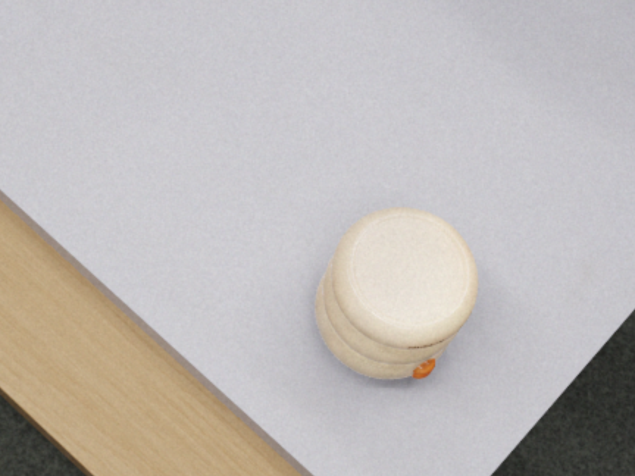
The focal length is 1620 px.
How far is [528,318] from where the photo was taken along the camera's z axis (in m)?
1.22

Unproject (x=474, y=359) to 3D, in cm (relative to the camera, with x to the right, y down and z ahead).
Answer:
(11.6, 9.0, 119.8)

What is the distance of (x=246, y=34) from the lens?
1273 mm

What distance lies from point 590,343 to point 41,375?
1.337 ft

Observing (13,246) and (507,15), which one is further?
(507,15)

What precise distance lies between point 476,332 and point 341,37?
26.4 centimetres

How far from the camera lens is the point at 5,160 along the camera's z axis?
119.7 centimetres

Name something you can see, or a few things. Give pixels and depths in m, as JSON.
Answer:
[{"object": "cream ribbed cup", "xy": [390, 281], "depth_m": 1.105}]

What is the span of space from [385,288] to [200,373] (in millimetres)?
156

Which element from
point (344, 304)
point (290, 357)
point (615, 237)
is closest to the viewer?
point (344, 304)

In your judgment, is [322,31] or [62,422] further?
[322,31]

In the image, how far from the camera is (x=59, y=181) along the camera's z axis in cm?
119.8

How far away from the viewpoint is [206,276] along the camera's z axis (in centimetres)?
118.8

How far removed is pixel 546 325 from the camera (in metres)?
1.22

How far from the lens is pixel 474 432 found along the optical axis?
1.18m

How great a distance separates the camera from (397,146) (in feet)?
4.13

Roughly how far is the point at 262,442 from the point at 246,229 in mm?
160

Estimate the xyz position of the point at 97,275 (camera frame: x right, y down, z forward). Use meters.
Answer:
(-0.159, 0.027, 1.174)
